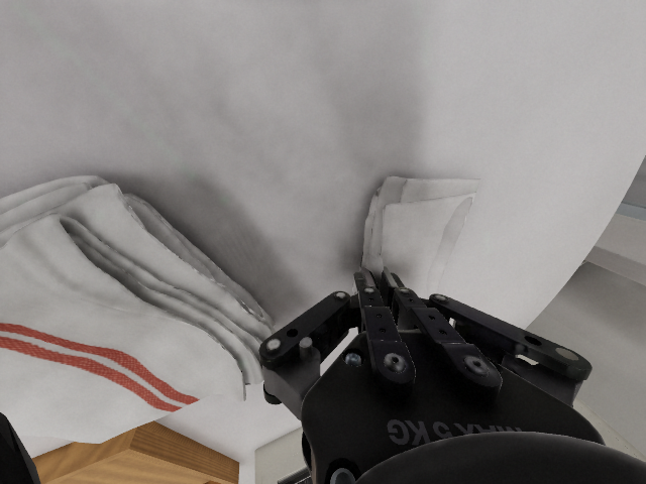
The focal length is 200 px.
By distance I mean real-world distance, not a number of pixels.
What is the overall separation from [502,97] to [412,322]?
164 mm

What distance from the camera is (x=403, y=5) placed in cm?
9.8

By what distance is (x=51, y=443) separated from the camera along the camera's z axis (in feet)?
0.602

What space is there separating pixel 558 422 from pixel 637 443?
0.746 meters

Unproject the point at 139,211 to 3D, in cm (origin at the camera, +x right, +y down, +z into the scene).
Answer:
(-9.2, -1.5, 10.0)

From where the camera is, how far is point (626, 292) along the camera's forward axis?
1.922ft

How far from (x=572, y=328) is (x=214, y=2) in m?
0.957

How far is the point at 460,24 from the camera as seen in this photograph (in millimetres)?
108

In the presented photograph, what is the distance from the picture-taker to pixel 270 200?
127 mm

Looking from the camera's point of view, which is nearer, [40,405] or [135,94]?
[135,94]

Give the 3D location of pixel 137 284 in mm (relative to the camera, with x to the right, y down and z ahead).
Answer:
(-79, 18, 85)

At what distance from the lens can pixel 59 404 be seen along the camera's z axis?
0.410 feet

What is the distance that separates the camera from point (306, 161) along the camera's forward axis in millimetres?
122

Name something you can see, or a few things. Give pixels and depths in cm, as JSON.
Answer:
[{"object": "wooden tray", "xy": [171, 453], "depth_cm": 21.7}]

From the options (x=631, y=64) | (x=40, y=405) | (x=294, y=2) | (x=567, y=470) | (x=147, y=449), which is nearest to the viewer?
(x=567, y=470)

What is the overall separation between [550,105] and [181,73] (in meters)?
0.245

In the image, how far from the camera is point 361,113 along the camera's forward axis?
11.7cm

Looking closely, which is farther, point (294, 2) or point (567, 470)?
point (294, 2)
